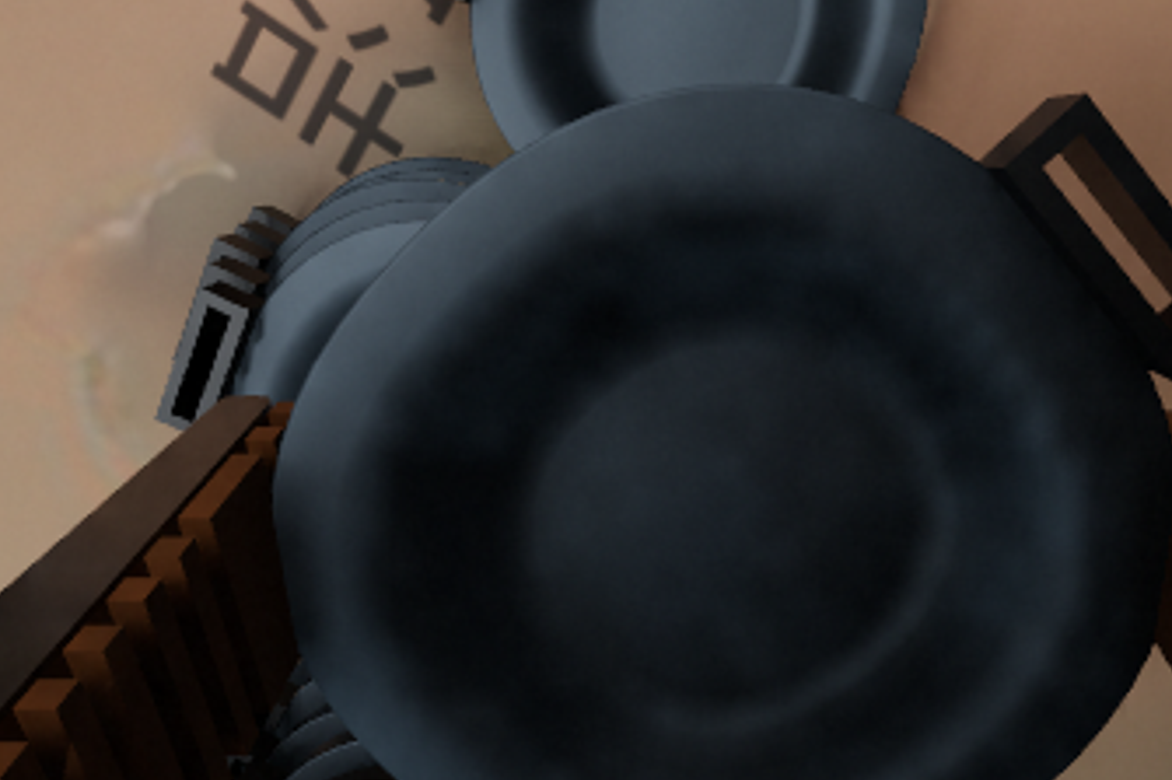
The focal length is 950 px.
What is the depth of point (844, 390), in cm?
7.1
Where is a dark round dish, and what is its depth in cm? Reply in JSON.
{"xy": [743, 624], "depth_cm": 7.7}
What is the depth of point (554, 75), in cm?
13.5
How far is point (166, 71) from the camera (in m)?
0.141
